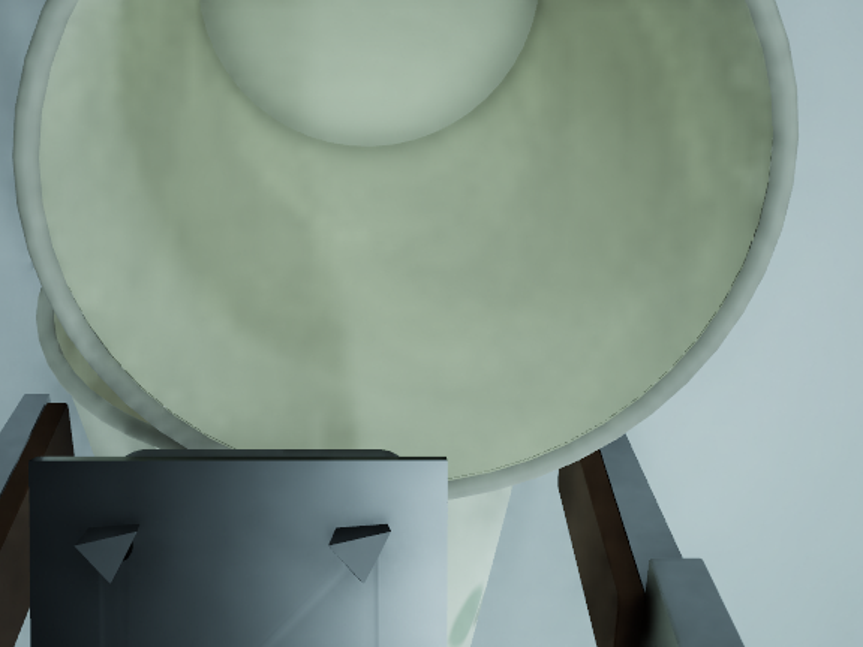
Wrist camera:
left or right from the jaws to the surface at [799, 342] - Right
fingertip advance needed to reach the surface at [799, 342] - 0.042 m
